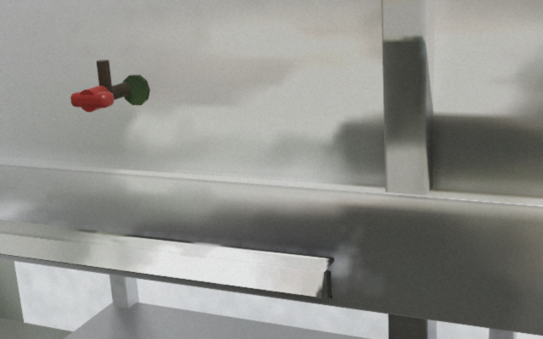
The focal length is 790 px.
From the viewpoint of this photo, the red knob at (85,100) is 74.5 cm away.
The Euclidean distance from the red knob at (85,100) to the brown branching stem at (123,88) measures 5.3 cm.
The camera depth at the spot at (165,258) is 76.7 cm.
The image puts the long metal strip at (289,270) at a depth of 71.2 cm.
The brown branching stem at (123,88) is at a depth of 78.7 cm.
